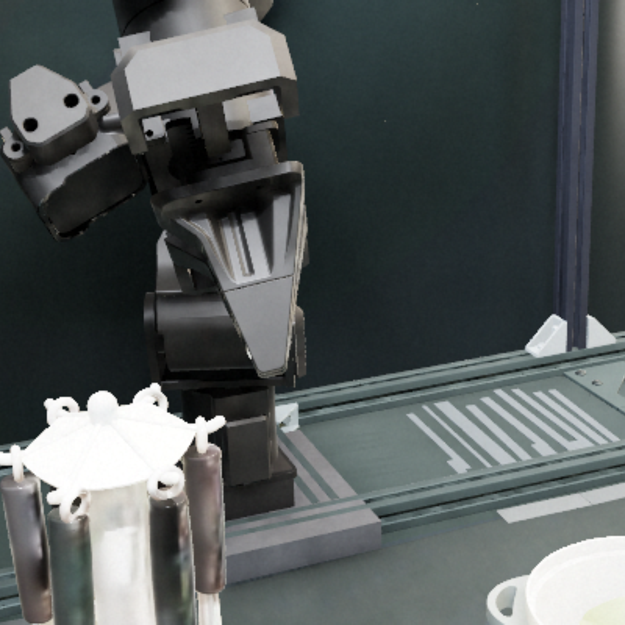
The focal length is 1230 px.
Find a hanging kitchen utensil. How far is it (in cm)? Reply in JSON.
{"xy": [171, 602], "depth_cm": 43.2}
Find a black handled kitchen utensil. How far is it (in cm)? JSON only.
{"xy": [67, 555], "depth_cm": 41.6}
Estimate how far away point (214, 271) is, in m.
0.476
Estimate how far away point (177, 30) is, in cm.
49.6
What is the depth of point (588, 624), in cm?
60.6
